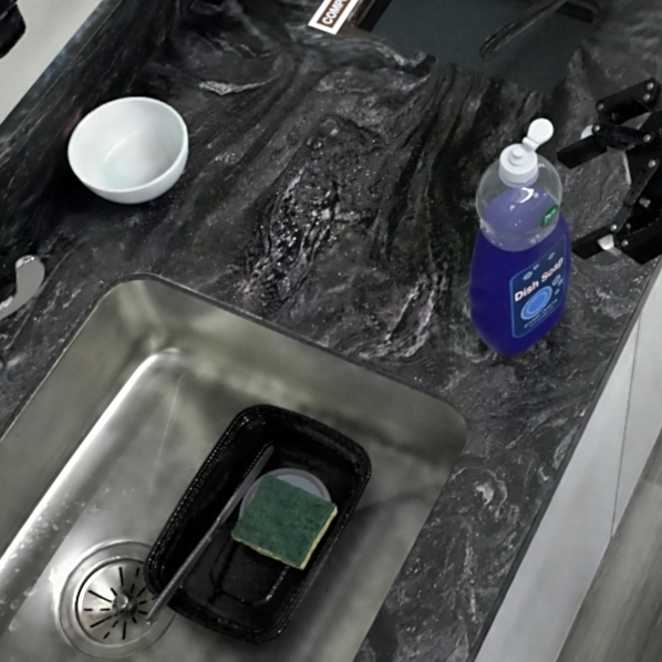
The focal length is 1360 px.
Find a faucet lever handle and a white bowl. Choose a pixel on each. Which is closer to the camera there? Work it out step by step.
Faucet lever handle: pixel (27, 270), depth ≈ 121.9 cm
White bowl: pixel (153, 148), depth ≈ 140.2 cm
Depths: 121.9 < 140.2
Closer to the camera: faucet lever handle
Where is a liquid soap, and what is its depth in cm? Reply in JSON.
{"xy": [508, 230], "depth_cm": 109.3}
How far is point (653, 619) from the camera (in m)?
2.019
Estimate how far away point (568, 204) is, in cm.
136.2
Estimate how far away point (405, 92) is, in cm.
144.2
